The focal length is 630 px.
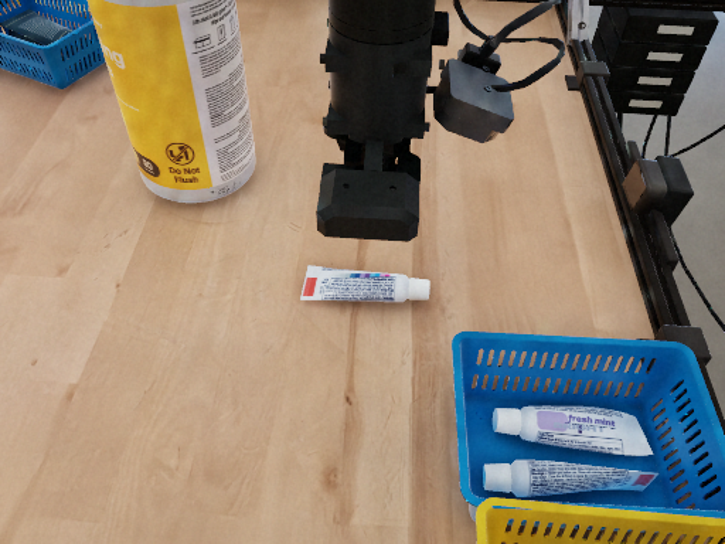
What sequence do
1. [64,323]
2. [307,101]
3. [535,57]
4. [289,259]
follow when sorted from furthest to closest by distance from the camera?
1. [535,57]
2. [307,101]
3. [289,259]
4. [64,323]

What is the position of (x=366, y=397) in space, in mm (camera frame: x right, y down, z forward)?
(2, 88, 442)

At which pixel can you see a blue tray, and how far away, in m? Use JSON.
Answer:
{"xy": [477, 454], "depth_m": 0.412}

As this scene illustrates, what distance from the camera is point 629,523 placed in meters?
0.332

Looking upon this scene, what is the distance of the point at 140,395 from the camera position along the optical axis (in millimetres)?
439

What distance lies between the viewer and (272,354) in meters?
0.464

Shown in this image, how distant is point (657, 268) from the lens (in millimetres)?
511

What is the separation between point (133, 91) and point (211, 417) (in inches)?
10.10

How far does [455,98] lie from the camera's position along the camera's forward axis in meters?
0.352

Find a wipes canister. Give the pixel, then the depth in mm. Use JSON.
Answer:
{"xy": [210, 155], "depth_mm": 535}

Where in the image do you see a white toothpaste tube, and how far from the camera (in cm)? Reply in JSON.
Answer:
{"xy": [327, 279], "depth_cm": 50.2}

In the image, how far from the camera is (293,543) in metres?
0.374

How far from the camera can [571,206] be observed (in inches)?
22.89

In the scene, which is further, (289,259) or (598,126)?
(598,126)

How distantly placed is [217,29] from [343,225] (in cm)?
22.8

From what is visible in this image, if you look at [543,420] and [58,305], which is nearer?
[543,420]

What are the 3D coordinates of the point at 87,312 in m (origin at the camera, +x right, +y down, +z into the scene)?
(-0.213, 0.031, 0.487)

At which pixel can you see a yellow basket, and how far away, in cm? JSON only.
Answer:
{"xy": [493, 531], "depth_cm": 34.7}

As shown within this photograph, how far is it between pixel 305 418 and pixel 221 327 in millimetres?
102

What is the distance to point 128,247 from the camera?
0.534m

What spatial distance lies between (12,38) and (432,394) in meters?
0.560
